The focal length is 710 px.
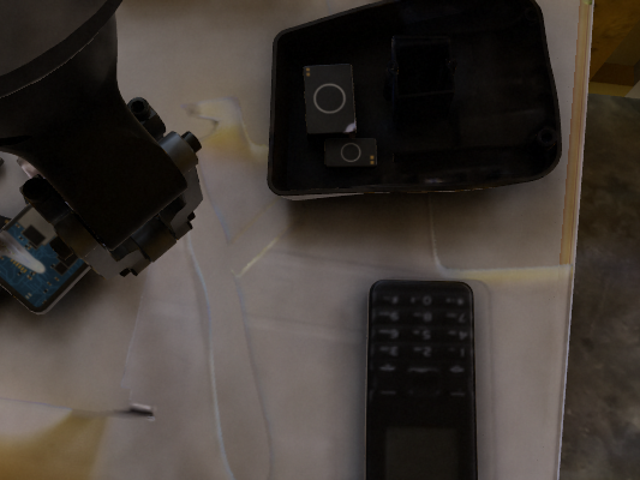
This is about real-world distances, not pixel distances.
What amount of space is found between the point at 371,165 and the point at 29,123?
226 millimetres

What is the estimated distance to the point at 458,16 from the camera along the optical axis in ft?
1.200

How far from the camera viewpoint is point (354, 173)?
0.346 meters

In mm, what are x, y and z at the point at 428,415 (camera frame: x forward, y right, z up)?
(309, 47, -77)

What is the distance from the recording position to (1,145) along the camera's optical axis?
0.140 meters

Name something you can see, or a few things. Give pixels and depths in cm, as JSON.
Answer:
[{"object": "black keypad phone", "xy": [410, 397], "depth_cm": 31.1}]

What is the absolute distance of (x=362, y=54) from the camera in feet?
1.185

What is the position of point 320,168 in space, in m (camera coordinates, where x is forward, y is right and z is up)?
(0.347, 0.000, 0.035)

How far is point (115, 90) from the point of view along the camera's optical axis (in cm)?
15.1

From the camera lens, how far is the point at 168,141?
167 mm

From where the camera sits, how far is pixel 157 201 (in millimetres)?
164

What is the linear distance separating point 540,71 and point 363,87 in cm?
8.5

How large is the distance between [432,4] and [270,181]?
12.1 centimetres

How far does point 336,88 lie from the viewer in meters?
0.345

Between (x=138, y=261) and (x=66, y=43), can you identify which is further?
(x=138, y=261)

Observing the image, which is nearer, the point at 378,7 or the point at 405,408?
the point at 405,408

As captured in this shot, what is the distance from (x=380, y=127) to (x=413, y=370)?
4.73 inches

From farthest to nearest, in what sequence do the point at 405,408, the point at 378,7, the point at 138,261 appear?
the point at 378,7, the point at 405,408, the point at 138,261
